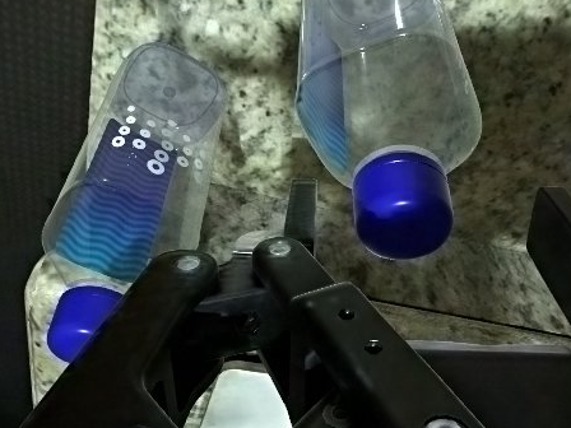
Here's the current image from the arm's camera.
camera depth of the water bottle at (x=397, y=14)	19.5 cm
the spot at (x=293, y=209) depth	14.3 cm
camera distance difference the spot at (x=32, y=242) vs the spot at (x=552, y=182)	145.1 cm
